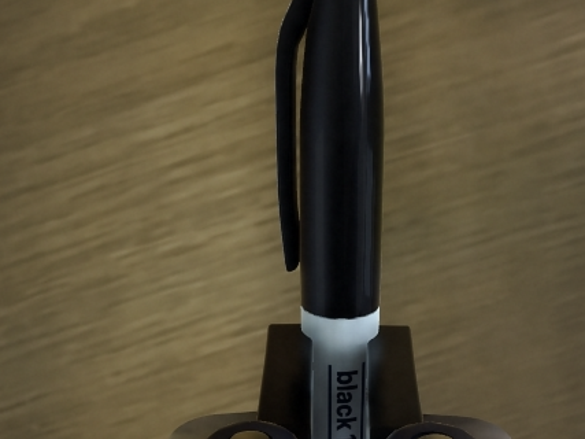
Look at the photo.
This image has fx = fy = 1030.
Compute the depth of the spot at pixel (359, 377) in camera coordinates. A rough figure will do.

Roughly 16 cm

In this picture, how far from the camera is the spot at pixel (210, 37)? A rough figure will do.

Roughly 20 cm

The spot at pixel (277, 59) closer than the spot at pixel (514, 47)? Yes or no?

Yes

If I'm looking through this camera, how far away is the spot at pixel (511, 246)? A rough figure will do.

Roughly 22 cm

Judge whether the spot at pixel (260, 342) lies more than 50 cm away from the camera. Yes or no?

No

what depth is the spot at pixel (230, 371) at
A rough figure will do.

Roughly 23 cm

